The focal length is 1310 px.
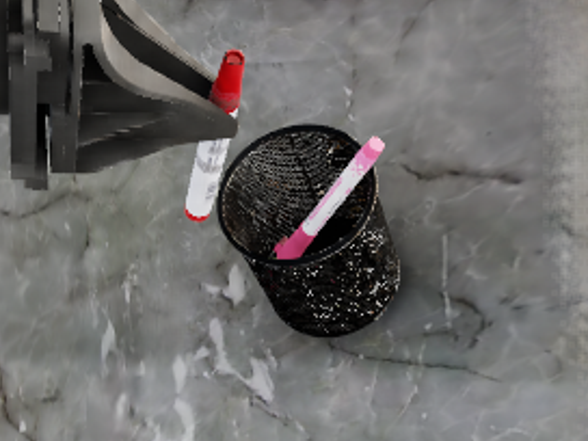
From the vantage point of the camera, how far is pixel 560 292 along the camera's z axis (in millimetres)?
759

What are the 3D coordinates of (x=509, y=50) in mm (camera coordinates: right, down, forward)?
(141, -111, 858)

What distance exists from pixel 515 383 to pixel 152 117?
0.275 m

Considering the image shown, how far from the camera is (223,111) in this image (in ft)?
1.990

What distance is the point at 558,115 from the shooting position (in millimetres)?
823

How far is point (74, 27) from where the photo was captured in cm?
51.4

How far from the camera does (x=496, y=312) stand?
0.762 meters

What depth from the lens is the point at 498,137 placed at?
2.708 feet

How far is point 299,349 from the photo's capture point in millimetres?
781

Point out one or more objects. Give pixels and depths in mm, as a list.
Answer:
- pink white marker (323, 210): 740 mm
- black mesh pen cup (314, 314): 755 mm

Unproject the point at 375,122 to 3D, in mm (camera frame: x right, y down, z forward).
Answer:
(53, -63, 854)

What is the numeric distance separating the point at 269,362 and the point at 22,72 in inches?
12.23

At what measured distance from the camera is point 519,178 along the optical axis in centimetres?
80.6
